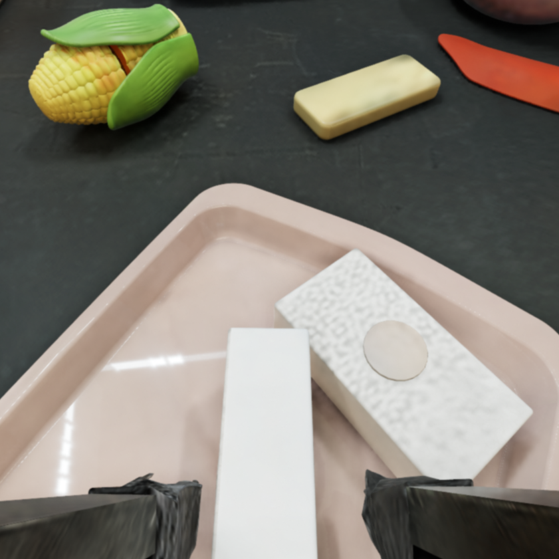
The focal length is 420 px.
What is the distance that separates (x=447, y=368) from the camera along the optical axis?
0.397ft

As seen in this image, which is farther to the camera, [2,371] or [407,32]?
[407,32]

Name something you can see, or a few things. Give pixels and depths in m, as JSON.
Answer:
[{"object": "toy corn cob", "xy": [142, 25], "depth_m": 0.181}, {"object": "white rectangular block", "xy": [271, 465], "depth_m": 0.092}]

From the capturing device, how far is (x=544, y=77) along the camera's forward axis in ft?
0.772

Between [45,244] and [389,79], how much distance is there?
7.28 inches

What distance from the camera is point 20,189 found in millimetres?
185

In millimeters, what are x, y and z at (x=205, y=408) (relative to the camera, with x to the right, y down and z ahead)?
(-24, 42, 134)

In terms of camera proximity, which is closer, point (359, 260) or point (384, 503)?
point (384, 503)

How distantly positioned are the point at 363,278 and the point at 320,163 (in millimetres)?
84

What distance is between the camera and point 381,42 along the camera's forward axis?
0.838ft

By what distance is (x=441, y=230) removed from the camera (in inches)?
7.05

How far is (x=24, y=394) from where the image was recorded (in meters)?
0.124

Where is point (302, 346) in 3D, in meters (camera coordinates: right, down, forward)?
(0.006, 0.017, 0.107)

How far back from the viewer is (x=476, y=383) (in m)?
0.119

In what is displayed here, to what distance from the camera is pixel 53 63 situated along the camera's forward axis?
172 mm

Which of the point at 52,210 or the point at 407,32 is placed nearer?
the point at 52,210

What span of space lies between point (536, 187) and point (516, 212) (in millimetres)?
21

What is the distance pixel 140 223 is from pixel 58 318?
5.0cm
